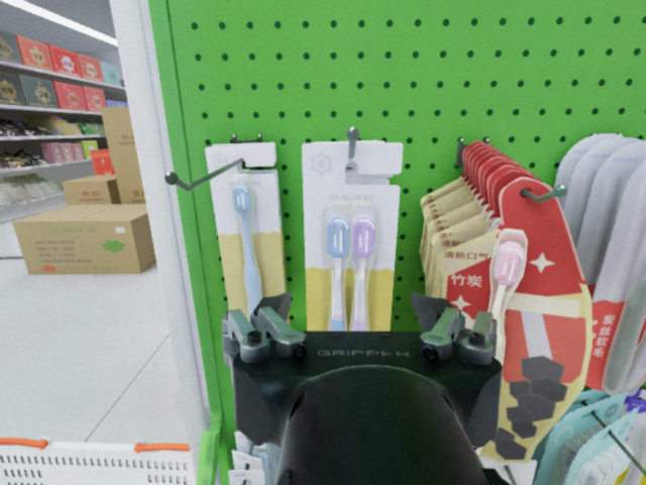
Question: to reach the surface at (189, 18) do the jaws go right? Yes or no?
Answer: No.

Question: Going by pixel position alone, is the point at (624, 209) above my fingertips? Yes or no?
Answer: Yes.

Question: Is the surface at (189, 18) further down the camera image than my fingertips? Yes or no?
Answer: No.

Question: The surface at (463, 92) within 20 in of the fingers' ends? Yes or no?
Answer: Yes.

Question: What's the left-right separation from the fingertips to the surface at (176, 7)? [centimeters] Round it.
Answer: 15 to the left

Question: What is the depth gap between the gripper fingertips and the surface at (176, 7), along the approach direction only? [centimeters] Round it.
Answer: 9

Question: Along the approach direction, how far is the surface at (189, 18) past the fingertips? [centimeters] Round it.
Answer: 9

